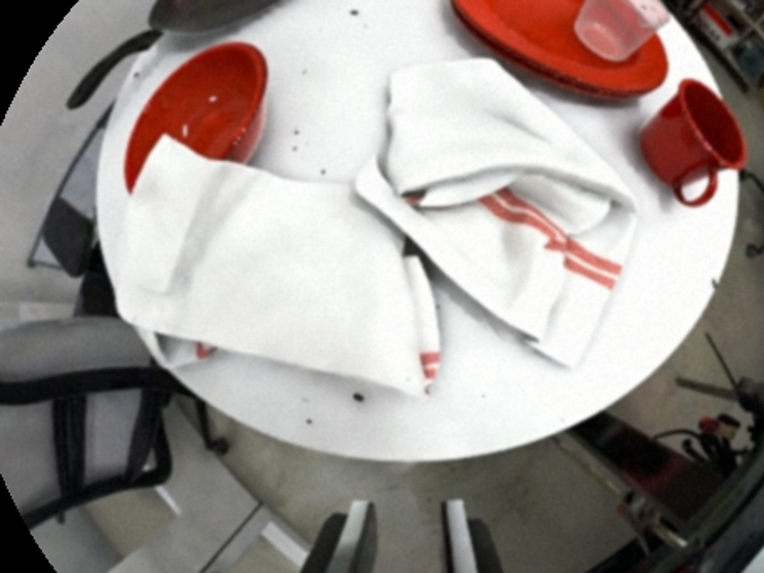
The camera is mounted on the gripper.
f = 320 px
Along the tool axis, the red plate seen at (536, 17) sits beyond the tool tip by 14 centimetres.
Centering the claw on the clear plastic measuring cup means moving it 19 centimetres to the right and 32 centimetres up.
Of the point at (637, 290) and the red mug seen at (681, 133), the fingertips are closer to the point at (637, 290).
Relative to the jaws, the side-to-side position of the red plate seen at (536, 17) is 13 centimetres to the right.
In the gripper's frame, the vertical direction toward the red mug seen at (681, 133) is up.
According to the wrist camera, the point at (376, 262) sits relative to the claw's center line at 10 centimetres up.
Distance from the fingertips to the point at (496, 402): 16 centimetres.
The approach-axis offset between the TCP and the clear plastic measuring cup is 9 centimetres.
